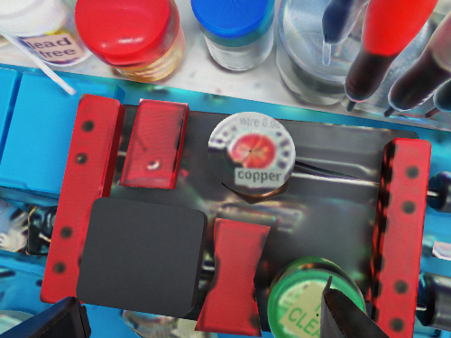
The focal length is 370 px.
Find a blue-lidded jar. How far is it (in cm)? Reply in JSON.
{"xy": [240, 58], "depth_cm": 14.9}
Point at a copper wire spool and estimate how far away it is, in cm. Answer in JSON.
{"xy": [241, 146], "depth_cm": 11.8}
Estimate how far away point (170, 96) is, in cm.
16.0
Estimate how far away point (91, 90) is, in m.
0.15
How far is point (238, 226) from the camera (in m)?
0.13
